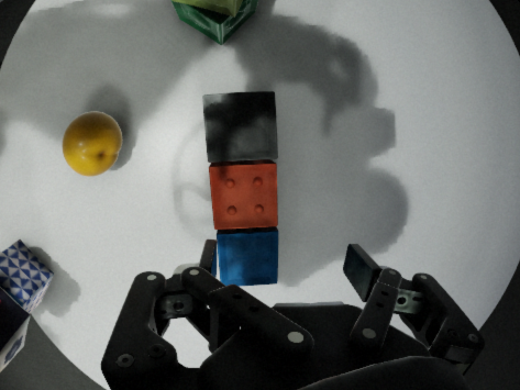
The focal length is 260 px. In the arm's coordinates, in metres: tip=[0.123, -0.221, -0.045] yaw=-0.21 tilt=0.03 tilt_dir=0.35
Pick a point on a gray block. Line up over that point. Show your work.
Gray block: at (232, 115)
Spot straight below the gripper: (270, 223)
Gap right in the picture ≈ -0.034 m
Gap up in the picture ≈ 0.087 m
Picture right, in the arm's axes = (cos(yaw), sin(yaw)) = (cos(-0.21), sin(-0.21)) = (0.978, -0.208)
Picture up, in the arm's axes = (-sin(yaw), cos(yaw)) = (0.208, 0.978)
Move = gap right × picture right + gap up × picture up = -0.034 × (0.978, -0.208) + 0.087 × (0.208, 0.978) = (-0.015, 0.092) m
Goal = tip + move = (0.123, -0.221) + (-0.015, 0.092) = (0.108, -0.129) m
Distance to move = √((-0.015)² + 0.092²) = 0.093 m
Lined up before moving (within 0.02 m)? 0.093 ≥ 0.02, so no
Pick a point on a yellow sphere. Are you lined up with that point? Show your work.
Yellow sphere: at (91, 130)
Spot straight below the gripper: (270, 223)
Gap right in the picture ≈ -0.151 m
Gap up in the picture ≈ 0.081 m
Picture right, in the arm's axes = (cos(yaw), sin(yaw)) = (cos(-0.21), sin(-0.21)) = (0.978, -0.208)
Picture up, in the arm's axes = (-sin(yaw), cos(yaw)) = (0.208, 0.978)
Move = gap right × picture right + gap up × picture up = -0.151 × (0.978, -0.208) + 0.081 × (0.208, 0.978) = (-0.131, 0.111) m
Goal = tip + move = (0.123, -0.221) + (-0.131, 0.111) = (-0.008, -0.110) m
Distance to move = √((-0.131)² + 0.111²) = 0.172 m
Lined up (within 0.02 m)? 0.172 ≥ 0.02, so no
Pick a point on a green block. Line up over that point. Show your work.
Green block: at (203, 21)
Spot straight below the gripper: (270, 223)
Gap right in the picture ≈ -0.059 m
Gap up in the picture ≈ 0.177 m
Picture right, in the arm's axes = (cos(yaw), sin(yaw)) = (cos(-0.21), sin(-0.21)) = (0.978, -0.208)
Picture up, in the arm's axes = (-sin(yaw), cos(yaw)) = (0.208, 0.978)
Move = gap right × picture right + gap up × picture up = -0.059 × (0.978, -0.208) + 0.177 × (0.208, 0.978) = (-0.021, 0.185) m
Goal = tip + move = (0.123, -0.221) + (-0.021, 0.185) = (0.102, -0.036) m
Distance to move = √((-0.021)² + 0.185²) = 0.186 m
Lined up before moving (within 0.02 m)? 0.186 ≥ 0.02, so no
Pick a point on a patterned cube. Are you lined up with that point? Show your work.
Patterned cube: at (25, 282)
Spot straight below the gripper: (270, 223)
Gap right in the picture ≈ -0.285 m
Gap up in the picture ≈ -0.082 m
Picture right, in the arm's axes = (cos(yaw), sin(yaw)) = (cos(-0.21), sin(-0.21)) = (0.978, -0.208)
Picture up, in the arm's axes = (-sin(yaw), cos(yaw)) = (0.208, 0.978)
Move = gap right × picture right + gap up × picture up = -0.285 × (0.978, -0.208) + (-0.082) × (0.208, 0.978) = (-0.296, -0.021) m
Goal = tip + move = (0.123, -0.221) + (-0.296, -0.021) = (-0.173, -0.242) m
Distance to move = √((-0.296)² + (-0.021)²) = 0.297 m
Lined up (within 0.02 m)? 0.297 ≥ 0.02, so no
